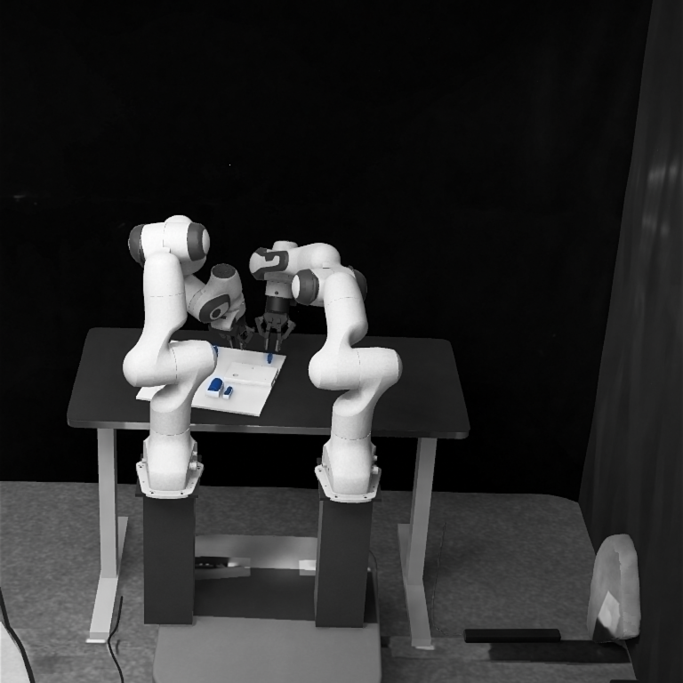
Length of the white sack (longest side)?
A) 0.34 metres
B) 0.58 metres
A)
